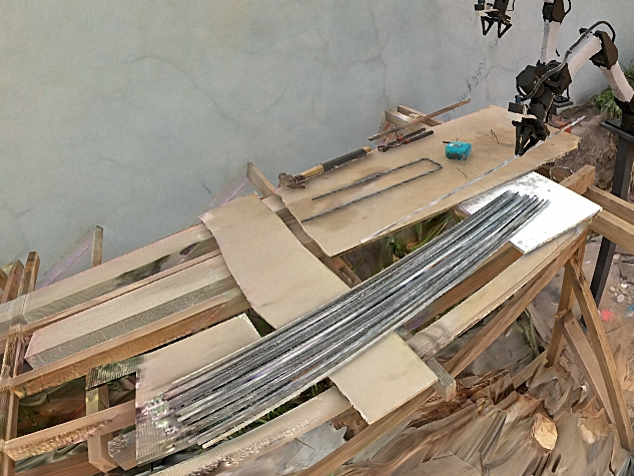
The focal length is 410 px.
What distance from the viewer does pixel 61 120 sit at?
4.588ft

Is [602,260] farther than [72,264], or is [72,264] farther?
[72,264]

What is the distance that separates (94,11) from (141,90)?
0.398 m

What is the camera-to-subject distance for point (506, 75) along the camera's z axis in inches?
88.64

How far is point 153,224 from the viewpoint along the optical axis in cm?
178.3

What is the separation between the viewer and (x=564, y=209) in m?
0.895

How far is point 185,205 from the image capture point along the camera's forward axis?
71.19 inches

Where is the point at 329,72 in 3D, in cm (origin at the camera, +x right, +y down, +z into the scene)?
(6.2, -77.3, 179.6)

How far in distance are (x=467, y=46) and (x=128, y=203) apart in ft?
6.526

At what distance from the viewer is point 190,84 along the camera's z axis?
61.76 inches

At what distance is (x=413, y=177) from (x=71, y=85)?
1.363 meters

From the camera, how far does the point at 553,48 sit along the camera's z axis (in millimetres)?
1377

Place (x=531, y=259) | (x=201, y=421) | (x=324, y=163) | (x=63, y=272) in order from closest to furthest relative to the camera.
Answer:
(x=201, y=421) → (x=531, y=259) → (x=324, y=163) → (x=63, y=272)

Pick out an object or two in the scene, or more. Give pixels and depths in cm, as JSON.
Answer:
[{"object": "long wooden beam", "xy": [277, 428], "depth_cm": 63.5}, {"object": "pale plywood plank", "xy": [245, 251], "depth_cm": 107.3}, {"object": "white board", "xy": [540, 230], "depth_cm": 85.9}]

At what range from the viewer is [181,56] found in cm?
149.8

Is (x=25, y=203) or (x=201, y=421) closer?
(x=201, y=421)

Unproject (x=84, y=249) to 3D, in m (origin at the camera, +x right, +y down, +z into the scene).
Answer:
(-1.083, 0.067, 1.685)

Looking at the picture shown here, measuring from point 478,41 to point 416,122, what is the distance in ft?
2.807
